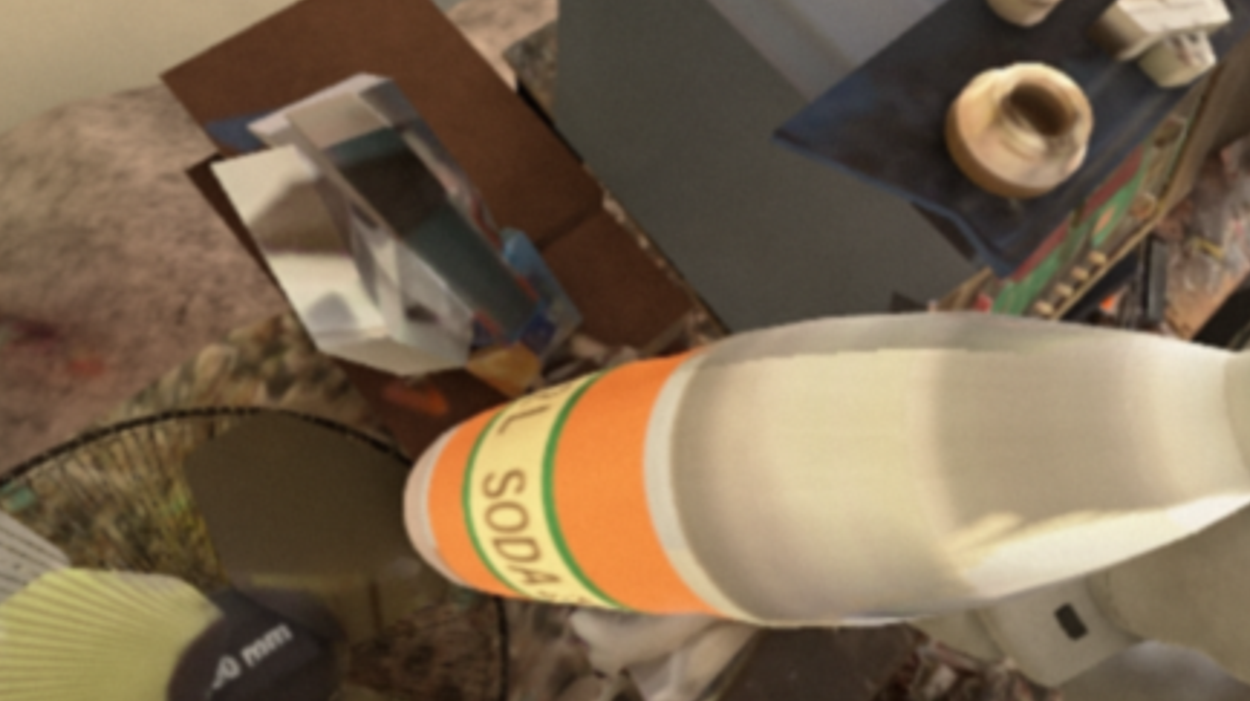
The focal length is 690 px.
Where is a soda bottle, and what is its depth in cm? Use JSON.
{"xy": [803, 494], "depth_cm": 17.6}
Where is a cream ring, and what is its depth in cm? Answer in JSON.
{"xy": [1026, 7], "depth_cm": 28.1}
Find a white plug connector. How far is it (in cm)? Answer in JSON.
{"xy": [1182, 30], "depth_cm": 28.1}
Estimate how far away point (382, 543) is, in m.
0.56
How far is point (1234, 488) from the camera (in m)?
0.13
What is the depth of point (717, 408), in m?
0.20
